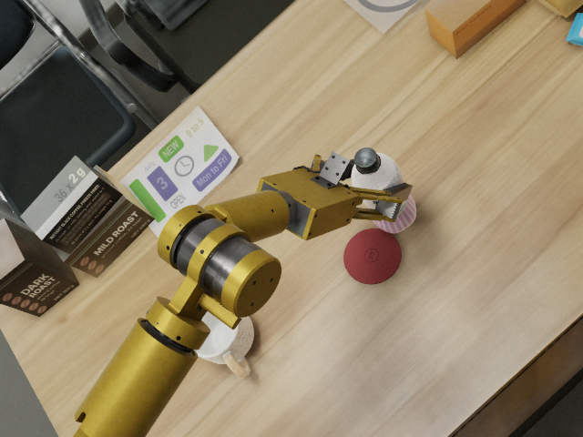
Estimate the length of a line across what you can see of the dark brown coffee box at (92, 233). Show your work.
True size ≈ 17.1 cm
Edges: (70, 265), (127, 188)
Apparent size = √((127 - 70)² + (265 - 188)²) = 96 px
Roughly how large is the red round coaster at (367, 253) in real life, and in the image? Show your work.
True size ≈ 9.1 cm
Edges: (351, 277), (392, 235)
Apparent size = √((392 - 351)² + (277 - 235)²) = 59 px
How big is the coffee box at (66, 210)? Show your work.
True size ≈ 13.9 cm
Edges: (41, 239), (100, 173)
Apparent size = √((100 - 41)² + (239 - 173)²) = 89 px
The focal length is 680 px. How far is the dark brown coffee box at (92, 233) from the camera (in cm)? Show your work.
Distance from the camera = focal length · true size / apparent size = 680 · 17.1 / 96 = 121.1 cm
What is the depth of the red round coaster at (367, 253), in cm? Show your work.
Distance from the camera = focal length · true size / apparent size = 680 · 9.1 / 59 = 104.9 cm
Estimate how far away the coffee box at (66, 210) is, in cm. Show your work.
Distance from the camera = focal length · true size / apparent size = 680 · 13.9 / 89 = 106.2 cm
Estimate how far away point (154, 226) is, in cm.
122.3
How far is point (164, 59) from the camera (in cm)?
181.6
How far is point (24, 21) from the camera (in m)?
1.895
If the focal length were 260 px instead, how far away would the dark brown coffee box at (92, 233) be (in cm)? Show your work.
Distance from the camera = focal length · true size / apparent size = 260 · 17.1 / 96 = 46.3 cm
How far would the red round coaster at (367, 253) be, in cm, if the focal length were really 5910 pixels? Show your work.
Distance from the camera = focal length · true size / apparent size = 5910 · 9.1 / 59 = 911.5 cm
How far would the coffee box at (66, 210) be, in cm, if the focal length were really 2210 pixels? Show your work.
Distance from the camera = focal length · true size / apparent size = 2210 · 13.9 / 89 = 345.2 cm
